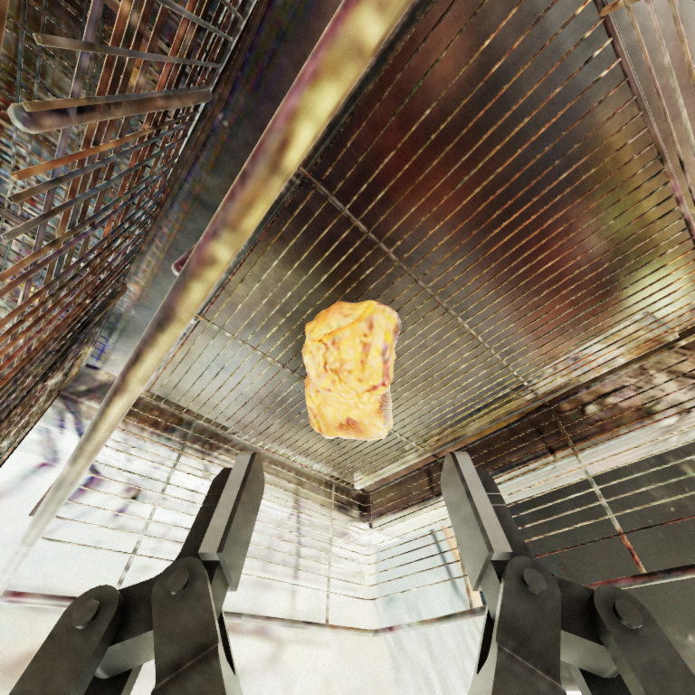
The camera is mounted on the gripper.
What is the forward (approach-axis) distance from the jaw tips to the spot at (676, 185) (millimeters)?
65 millimeters
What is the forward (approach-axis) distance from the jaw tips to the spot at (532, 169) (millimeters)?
88 millimeters
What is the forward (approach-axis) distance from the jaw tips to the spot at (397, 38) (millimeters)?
56 millimeters
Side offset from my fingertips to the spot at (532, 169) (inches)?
right by 3.5 inches
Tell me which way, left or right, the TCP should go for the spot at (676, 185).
right
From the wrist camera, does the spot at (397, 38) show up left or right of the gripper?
right
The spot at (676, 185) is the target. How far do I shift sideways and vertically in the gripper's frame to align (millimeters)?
right by 140 millimeters; up by 97 millimeters
